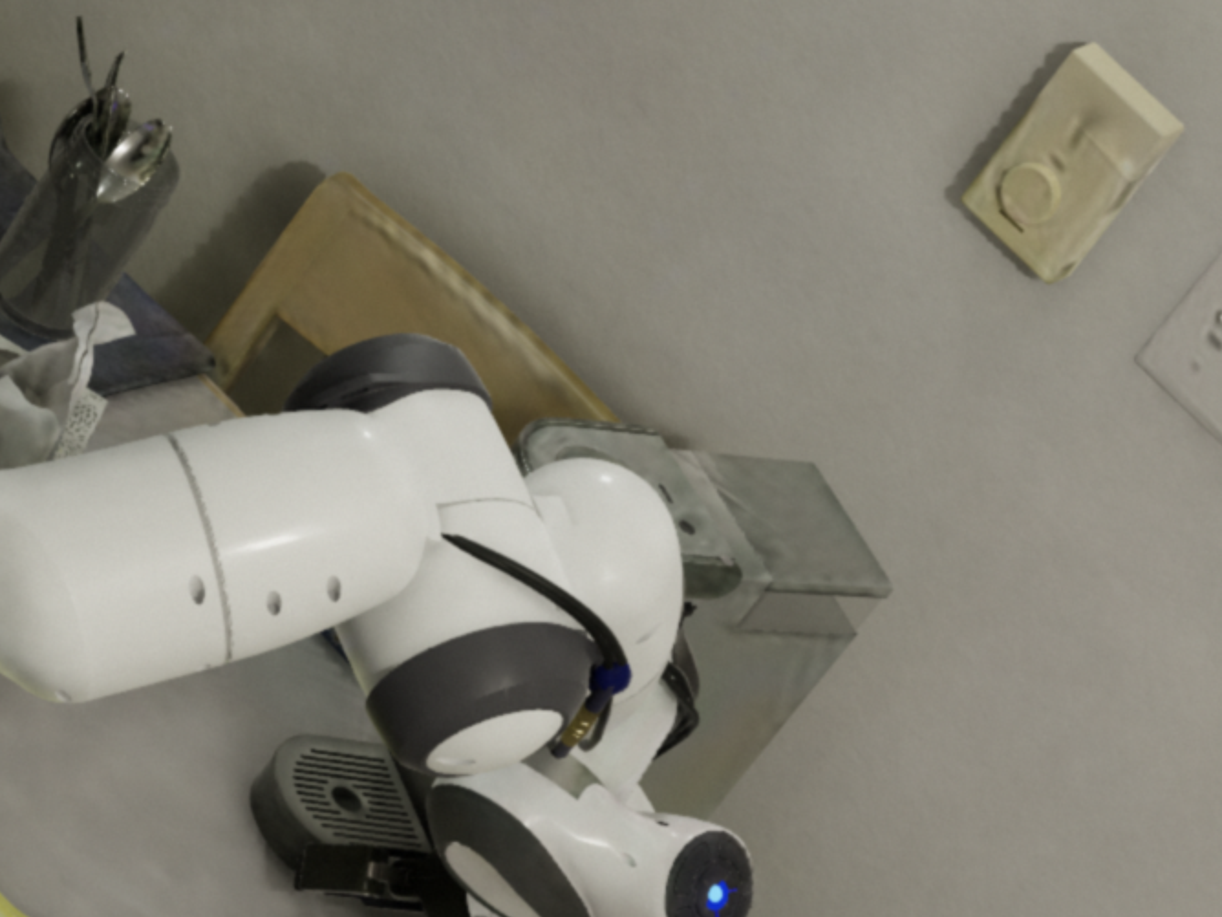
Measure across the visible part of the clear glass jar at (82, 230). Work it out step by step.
Physical size ~ 7.7 cm
Edge pixels: (27, 196), (131, 261)
Apparent size = sqrt((131 - 27)**2 + (261 - 196)**2) = 123 px
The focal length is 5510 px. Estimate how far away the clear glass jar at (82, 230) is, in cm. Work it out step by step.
Depth = focal length * physical size / apparent size = 5510 * 7.7 / 123 = 344.9 cm
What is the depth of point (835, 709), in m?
3.560
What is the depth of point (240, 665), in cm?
338.7
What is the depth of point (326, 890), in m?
3.177
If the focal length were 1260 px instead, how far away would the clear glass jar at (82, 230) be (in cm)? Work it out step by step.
Depth = focal length * physical size / apparent size = 1260 * 7.7 / 123 = 78.9 cm
